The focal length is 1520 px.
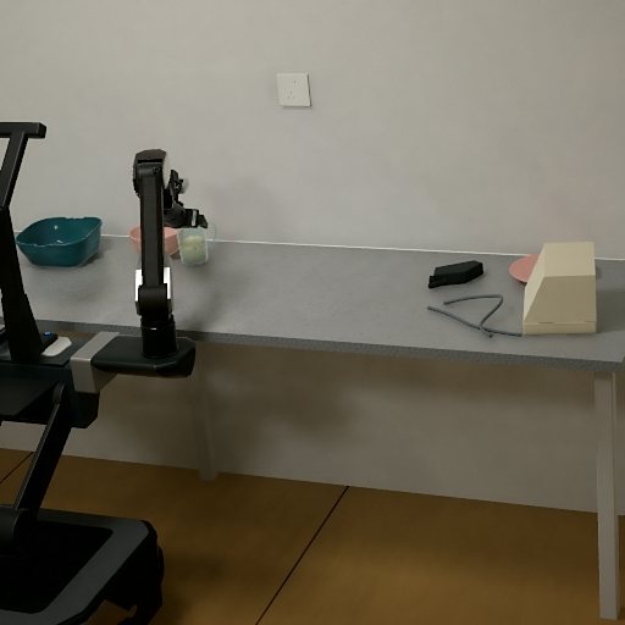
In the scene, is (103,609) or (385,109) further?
(385,109)

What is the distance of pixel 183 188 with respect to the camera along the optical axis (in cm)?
384.7

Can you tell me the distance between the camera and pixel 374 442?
13.771 ft

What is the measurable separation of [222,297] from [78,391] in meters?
0.450

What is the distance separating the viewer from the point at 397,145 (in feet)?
12.486

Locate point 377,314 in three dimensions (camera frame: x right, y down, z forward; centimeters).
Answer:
(15.3, 0.4, 355.1)

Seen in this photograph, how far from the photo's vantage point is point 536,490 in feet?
13.355

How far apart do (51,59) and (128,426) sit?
43.82 inches

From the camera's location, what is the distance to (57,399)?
11.512 feet

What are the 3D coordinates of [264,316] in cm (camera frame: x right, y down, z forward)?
(-11.5, 1.0, 360.2)

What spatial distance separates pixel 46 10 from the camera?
4012mm

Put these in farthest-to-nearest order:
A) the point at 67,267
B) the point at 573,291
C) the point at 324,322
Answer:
the point at 67,267
the point at 324,322
the point at 573,291

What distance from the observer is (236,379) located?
14.039ft

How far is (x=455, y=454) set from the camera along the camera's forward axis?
13.508 feet

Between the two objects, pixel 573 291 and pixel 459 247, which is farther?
pixel 459 247

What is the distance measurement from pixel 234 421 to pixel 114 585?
3.124 feet

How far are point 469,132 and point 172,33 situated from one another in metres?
0.816
